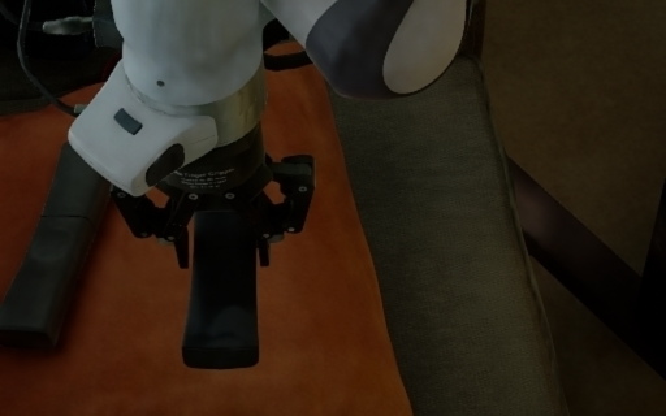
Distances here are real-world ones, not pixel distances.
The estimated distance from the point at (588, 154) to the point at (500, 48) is 0.7 feet.
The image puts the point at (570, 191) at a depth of 7.3 feet.
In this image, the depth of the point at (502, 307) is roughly 5.3 feet.
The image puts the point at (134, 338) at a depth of 4.7 feet.
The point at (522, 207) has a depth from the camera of 6.8 feet.
